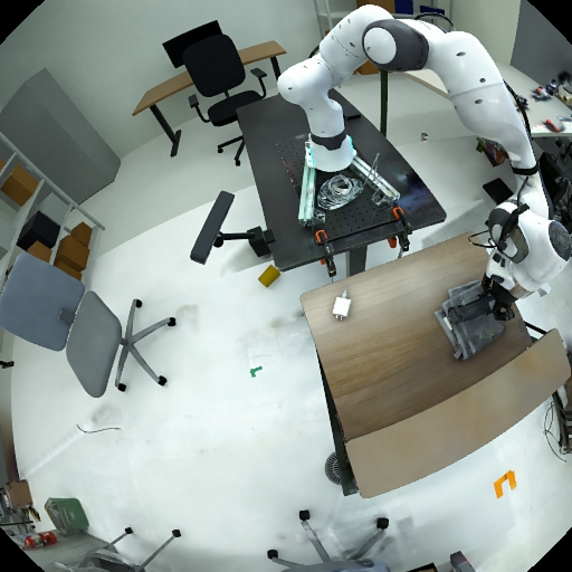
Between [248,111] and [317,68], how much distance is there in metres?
0.96

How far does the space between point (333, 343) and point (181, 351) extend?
121.1cm

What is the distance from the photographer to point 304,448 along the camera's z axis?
115.9 cm

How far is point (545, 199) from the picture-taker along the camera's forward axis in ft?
0.99

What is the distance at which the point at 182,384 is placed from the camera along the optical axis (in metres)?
1.44

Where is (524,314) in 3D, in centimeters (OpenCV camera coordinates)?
(148.5, 17.7, 111.1)

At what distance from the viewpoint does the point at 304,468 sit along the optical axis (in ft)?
3.65

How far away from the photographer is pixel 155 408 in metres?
1.41

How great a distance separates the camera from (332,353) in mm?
653

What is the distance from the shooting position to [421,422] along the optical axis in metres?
0.43

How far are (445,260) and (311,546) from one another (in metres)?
1.57

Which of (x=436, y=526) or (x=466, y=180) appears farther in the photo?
(x=466, y=180)

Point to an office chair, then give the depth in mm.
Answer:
[355,558], 722 mm

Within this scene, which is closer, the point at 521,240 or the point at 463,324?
the point at 521,240

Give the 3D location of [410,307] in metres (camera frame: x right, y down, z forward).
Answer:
(0.342, 0.060, 0.650)

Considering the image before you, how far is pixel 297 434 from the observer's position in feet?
3.93

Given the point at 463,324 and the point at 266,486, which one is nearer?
the point at 463,324

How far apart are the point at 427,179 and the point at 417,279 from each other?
143.0 centimetres
